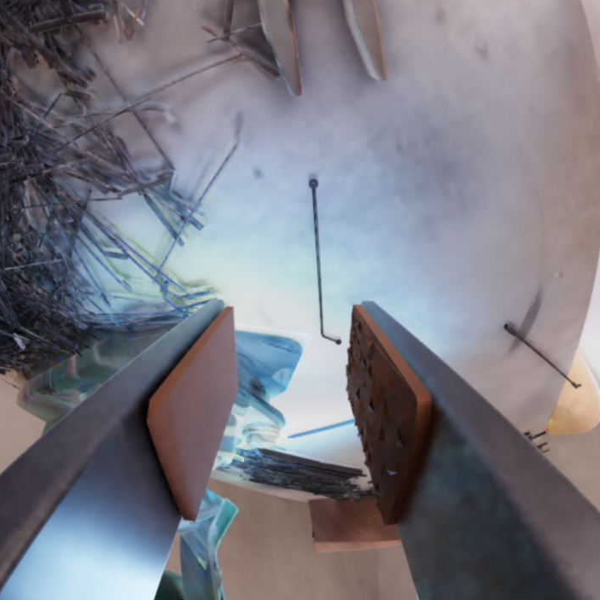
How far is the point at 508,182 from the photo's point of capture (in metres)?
0.094

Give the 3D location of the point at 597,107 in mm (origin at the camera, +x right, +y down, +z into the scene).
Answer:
(111, -73, 64)

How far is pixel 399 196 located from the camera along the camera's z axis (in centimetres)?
10.2

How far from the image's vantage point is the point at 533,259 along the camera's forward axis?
0.118 m

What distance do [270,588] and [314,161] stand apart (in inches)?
74.83

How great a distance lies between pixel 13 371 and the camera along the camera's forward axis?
21.5 centimetres

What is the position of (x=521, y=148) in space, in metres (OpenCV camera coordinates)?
(0.078, -0.054, 0.084)

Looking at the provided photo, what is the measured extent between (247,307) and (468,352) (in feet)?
0.436

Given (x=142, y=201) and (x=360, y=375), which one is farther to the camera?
(x=142, y=201)

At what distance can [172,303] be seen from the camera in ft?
0.445

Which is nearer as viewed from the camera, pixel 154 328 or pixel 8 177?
pixel 8 177

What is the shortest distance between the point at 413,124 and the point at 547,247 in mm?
89

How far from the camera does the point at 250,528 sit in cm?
127.9

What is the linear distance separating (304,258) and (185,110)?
7.0 cm

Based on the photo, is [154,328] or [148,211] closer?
[148,211]

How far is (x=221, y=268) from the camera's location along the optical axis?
0.127 metres

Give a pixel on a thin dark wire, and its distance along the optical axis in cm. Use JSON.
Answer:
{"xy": [311, 185], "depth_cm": 9.8}

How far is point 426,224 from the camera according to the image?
0.110 meters
